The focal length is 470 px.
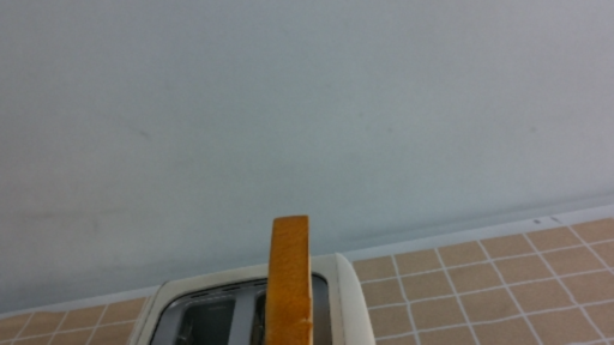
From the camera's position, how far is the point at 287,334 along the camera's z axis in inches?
6.34

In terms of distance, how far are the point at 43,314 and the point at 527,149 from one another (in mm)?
580

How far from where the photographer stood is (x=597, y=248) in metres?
0.464

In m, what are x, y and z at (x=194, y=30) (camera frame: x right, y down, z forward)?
(-0.104, -0.132, 0.434)

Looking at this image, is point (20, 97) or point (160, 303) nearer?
point (160, 303)

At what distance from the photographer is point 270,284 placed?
18.5 centimetres

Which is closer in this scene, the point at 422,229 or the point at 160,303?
the point at 160,303

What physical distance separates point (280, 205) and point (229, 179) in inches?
2.49

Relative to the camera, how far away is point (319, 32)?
0.438 meters

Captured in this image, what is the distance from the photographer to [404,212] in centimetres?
52.7

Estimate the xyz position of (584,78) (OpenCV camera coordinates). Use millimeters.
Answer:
(276, -94, 463)

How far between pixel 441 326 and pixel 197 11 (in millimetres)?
361

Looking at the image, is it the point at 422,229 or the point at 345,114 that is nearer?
the point at 345,114

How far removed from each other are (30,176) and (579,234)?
22.97 inches

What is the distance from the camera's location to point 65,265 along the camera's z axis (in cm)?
54.7

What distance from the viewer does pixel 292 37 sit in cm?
43.9

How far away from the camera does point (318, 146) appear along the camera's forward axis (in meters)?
0.489
